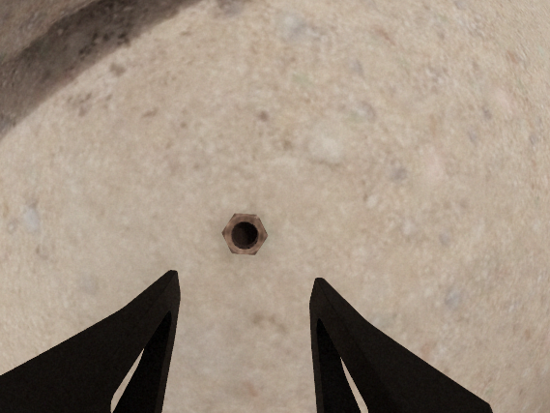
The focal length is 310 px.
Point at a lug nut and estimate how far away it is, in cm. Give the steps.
Location: (243, 235)
Edge pixels: (232, 253), (257, 214)
Size in pixels = sqrt((257 - 232)^2 + (253 - 214)^2) = 46 px
True size: about 2.2 cm
Distance from the camera = focal length * true size / size in pixels = 310 * 2.2 / 46 = 14.8 cm
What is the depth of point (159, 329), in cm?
9.4
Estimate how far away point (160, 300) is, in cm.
8.5
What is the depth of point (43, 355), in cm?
4.7
